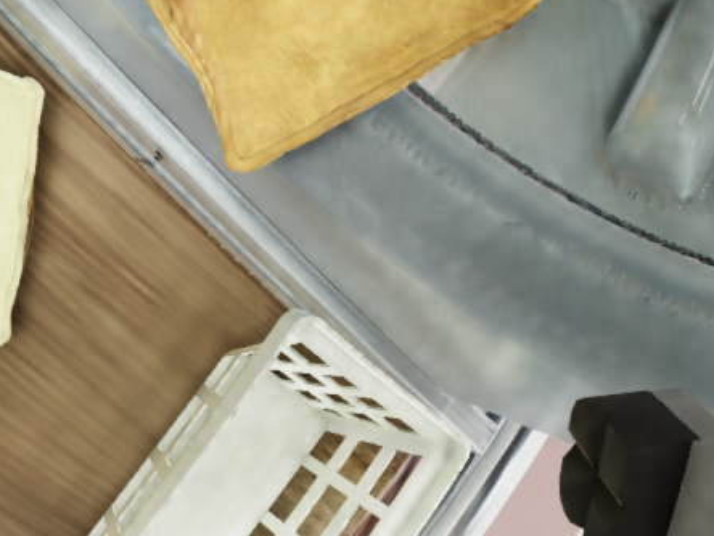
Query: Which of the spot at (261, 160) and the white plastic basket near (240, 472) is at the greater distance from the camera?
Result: the white plastic basket near (240, 472)
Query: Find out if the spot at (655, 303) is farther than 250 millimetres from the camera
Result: no
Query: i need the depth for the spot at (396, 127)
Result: ~188 millimetres
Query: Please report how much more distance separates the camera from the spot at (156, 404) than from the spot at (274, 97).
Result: ~115 millimetres
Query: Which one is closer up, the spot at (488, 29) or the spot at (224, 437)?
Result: the spot at (488, 29)
